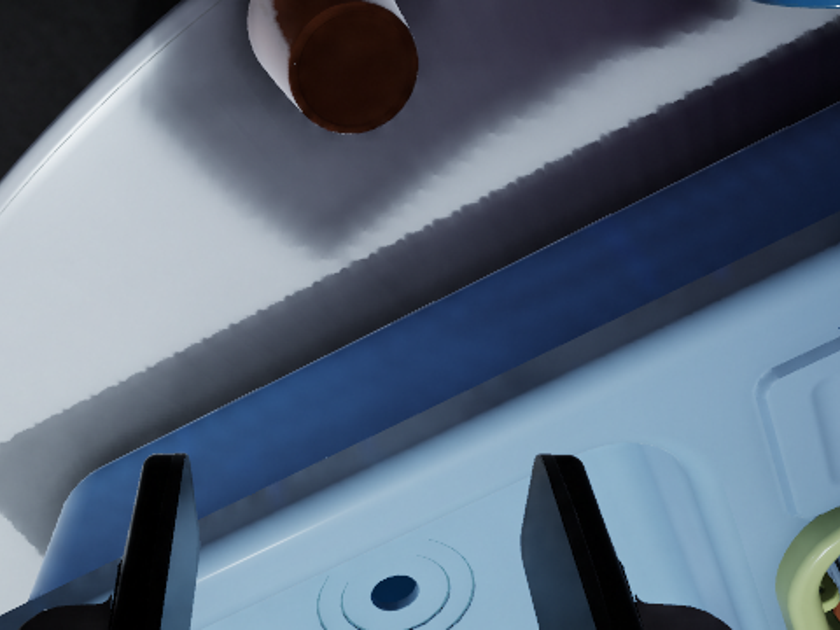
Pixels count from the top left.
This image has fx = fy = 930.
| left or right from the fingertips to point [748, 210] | right |
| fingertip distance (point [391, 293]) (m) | 0.17 |
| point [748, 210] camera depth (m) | 0.26 |
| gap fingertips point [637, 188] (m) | 0.20 |
